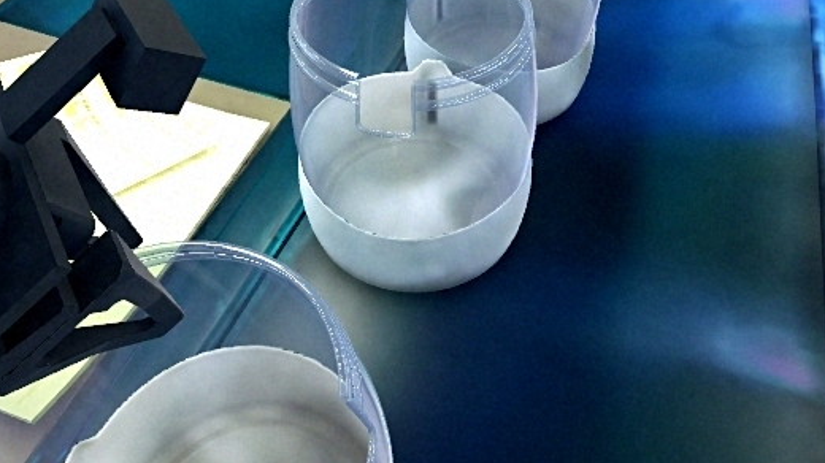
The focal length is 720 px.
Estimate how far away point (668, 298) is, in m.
0.496
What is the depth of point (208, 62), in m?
0.688
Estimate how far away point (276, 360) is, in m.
0.402
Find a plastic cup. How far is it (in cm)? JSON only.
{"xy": [376, 73], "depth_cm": 55.8}
